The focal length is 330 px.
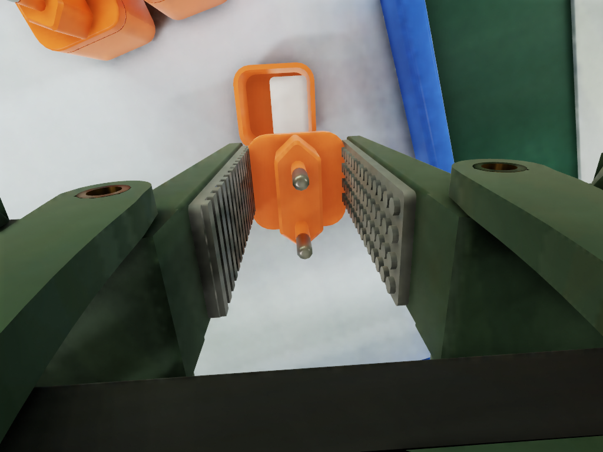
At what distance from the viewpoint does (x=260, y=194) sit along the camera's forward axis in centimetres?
11.4

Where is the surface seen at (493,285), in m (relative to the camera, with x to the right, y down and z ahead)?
(0.024, 0.008, 0.042)

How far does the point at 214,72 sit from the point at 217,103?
0.047ft

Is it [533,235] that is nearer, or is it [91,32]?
[533,235]

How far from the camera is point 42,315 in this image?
0.020m

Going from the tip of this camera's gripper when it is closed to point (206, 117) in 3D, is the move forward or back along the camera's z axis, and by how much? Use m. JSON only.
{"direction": "forward", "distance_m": 0.052}

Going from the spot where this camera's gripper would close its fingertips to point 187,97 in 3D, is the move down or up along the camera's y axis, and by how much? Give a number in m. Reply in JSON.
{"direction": "up", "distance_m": 0.045}

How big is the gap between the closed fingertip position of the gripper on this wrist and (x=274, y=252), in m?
0.089

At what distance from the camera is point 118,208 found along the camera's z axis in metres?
0.034

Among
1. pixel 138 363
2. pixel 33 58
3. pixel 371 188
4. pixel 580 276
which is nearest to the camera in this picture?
pixel 580 276

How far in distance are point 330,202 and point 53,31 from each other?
117mm

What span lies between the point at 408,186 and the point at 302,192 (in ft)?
0.143

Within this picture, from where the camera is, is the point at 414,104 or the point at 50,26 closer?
the point at 50,26

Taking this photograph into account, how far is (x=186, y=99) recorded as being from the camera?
0.166 m

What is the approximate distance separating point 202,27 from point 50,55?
72 millimetres

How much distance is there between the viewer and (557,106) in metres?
0.185

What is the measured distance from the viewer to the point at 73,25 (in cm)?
11.1

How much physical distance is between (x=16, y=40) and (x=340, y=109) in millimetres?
153

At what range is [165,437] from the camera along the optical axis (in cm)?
1.6

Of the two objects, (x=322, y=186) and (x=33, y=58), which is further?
(x=33, y=58)

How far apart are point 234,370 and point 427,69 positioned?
21.2 centimetres

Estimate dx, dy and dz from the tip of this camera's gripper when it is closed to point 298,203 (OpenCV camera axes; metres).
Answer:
(0.001, 0.011, -0.020)

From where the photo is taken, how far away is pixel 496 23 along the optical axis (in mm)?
169

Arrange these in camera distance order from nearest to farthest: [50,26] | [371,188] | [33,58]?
[371,188] → [50,26] → [33,58]

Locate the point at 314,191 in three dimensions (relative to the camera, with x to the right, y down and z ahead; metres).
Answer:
(0.004, -0.010, 0.096)

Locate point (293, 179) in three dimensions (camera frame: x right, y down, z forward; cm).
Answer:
(-0.2, -1.1, 7.6)

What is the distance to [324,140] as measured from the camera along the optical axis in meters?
0.109
